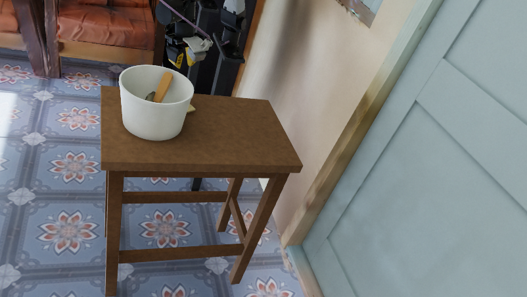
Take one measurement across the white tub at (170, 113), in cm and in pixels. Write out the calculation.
Actual size: about 18.2 cm
Opposite edges: (121, 102), (189, 102)
Apparent size = 189 - 121 = 68 px
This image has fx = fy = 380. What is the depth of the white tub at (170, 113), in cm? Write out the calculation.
Depth = focal length * actual size / apparent size = 380 * 18.2 / 68 = 101.7 cm
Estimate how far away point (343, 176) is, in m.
1.516
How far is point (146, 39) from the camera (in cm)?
231.2
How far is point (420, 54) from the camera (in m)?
1.158
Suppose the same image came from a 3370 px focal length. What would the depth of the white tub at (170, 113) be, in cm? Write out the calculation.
Depth = focal length * actual size / apparent size = 3370 * 18.2 / 68 = 902.0 cm
